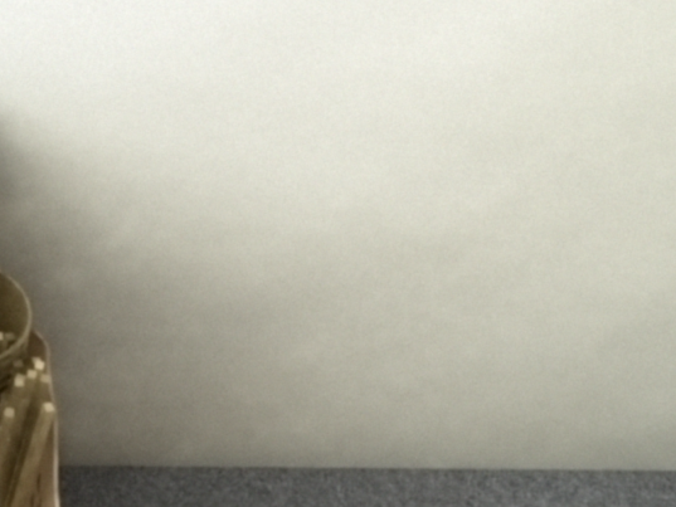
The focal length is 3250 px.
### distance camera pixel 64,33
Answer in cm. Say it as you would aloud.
one hundred thirty-two centimetres

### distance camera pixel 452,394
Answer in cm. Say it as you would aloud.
one hundred fifty-five centimetres

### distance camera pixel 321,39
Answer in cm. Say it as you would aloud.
one hundred thirty-four centimetres

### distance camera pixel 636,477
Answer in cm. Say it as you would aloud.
one hundred sixty-two centimetres

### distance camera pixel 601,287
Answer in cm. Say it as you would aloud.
one hundred fifty centimetres

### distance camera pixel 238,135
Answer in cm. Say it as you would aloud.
one hundred thirty-eight centimetres

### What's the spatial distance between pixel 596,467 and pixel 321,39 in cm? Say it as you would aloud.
thirty-six centimetres

